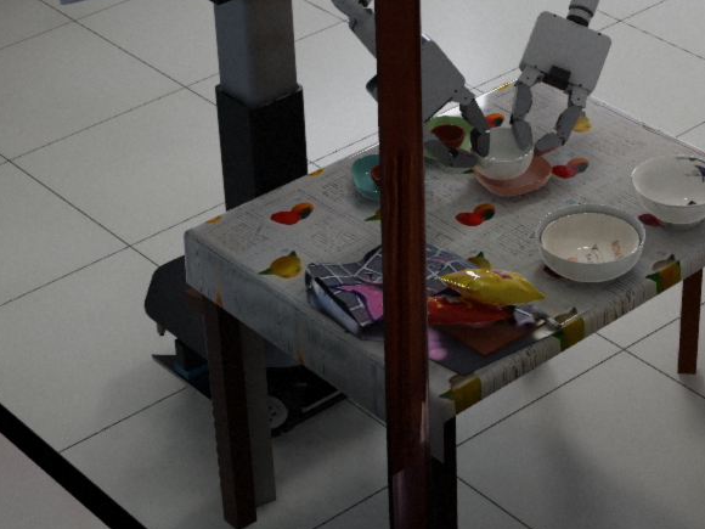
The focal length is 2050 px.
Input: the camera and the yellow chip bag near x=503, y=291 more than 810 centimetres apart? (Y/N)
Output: N.
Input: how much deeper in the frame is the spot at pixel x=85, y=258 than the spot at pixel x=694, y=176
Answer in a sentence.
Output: It's 129 centimetres farther away.
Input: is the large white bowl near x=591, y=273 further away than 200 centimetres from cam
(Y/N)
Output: Y.
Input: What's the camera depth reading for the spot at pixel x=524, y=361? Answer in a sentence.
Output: The spot at pixel x=524, y=361 sits about 358 centimetres away.
